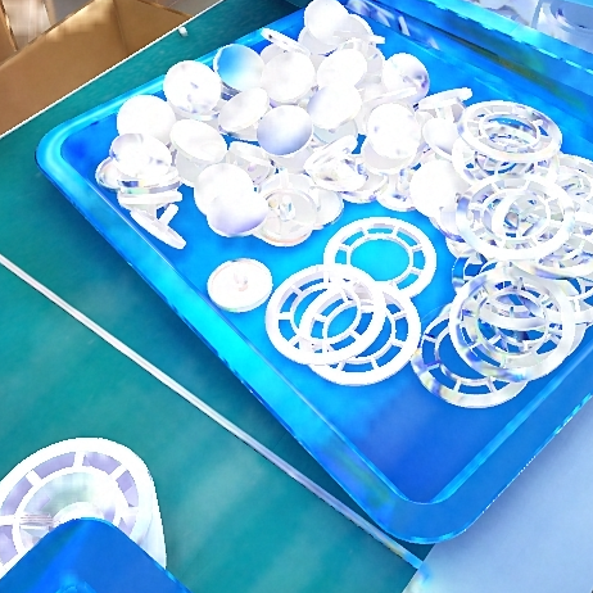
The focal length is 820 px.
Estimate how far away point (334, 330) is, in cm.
40.2
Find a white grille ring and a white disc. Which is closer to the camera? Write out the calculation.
White grille ring: at (503, 256), depth: about 39.3 cm
White disc: at (140, 149), depth: about 44.4 cm
Depths: 39.3 < 44.4
Closer to the camera: white grille ring
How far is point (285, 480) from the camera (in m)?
0.35
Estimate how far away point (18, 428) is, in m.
0.37
